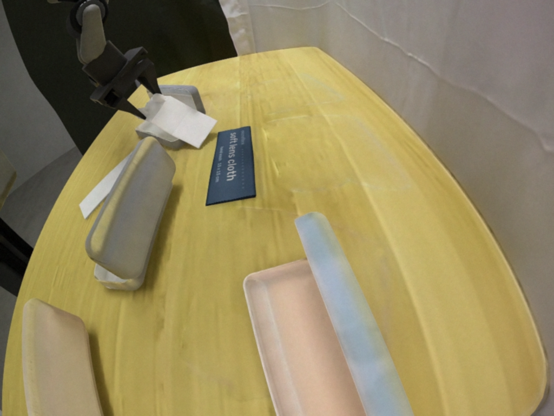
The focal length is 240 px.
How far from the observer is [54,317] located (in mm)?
131

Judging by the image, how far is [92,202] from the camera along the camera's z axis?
12.00 inches

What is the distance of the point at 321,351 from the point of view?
0.160 meters

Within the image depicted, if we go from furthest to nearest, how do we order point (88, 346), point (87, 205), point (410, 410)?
point (87, 205)
point (88, 346)
point (410, 410)

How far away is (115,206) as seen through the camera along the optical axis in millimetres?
180

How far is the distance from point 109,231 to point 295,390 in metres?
0.193

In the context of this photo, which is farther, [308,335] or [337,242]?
[308,335]

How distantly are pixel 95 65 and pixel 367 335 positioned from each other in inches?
15.77

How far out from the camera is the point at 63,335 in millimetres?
130

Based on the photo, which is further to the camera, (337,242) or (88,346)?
(88,346)

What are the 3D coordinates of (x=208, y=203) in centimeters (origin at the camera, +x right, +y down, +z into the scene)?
(-7.9, -0.5, 27.1)

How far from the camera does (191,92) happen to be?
33.5 centimetres

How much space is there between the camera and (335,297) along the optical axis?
4.34 inches

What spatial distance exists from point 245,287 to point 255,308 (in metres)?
0.020

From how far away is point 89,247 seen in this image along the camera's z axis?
5.99 inches

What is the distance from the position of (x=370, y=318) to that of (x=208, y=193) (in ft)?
0.759

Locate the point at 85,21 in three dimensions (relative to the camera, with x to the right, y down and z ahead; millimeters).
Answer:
(-239, -232, 168)
